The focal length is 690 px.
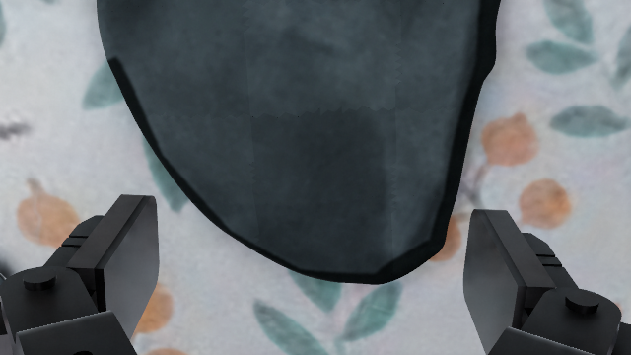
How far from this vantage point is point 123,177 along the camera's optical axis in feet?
0.835

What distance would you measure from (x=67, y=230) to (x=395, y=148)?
12.8 centimetres

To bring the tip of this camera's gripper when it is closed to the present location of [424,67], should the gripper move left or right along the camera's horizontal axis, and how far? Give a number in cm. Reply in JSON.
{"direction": "right", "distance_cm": 3.7}

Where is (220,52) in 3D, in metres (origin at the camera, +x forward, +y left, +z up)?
(0.227, 0.031, 0.041)

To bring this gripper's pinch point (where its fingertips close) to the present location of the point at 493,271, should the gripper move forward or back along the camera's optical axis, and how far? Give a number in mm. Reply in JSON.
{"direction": "back", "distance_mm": 23}

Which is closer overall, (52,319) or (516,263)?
(52,319)

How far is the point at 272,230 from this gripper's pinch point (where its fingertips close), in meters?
0.097

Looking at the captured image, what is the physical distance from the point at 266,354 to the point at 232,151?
3.66 inches

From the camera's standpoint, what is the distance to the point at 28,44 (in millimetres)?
237

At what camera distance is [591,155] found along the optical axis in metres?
0.250

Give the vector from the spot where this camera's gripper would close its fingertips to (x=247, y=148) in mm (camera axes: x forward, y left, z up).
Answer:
(82, 23, 24)

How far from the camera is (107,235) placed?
12.9 centimetres

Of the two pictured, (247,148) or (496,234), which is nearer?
(496,234)

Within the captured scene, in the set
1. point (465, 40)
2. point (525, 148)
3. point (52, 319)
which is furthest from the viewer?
point (525, 148)

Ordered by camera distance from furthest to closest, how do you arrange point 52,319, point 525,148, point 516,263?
point 525,148, point 516,263, point 52,319

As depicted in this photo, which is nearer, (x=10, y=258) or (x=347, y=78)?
(x=347, y=78)

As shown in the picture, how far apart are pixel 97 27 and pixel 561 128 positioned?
16.6 centimetres

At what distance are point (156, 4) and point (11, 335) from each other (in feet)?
0.483

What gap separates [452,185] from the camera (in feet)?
0.813

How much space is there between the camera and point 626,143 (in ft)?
0.814

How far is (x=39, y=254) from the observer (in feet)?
0.874

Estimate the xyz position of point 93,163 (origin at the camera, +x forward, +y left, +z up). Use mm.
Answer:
(253, 81, 5)

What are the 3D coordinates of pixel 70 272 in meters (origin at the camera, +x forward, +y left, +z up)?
(0.113, 0.040, -0.016)

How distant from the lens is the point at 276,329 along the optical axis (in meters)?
0.278

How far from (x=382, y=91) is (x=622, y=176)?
9.6cm

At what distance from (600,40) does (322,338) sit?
0.153 m

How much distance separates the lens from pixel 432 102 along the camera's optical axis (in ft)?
0.772
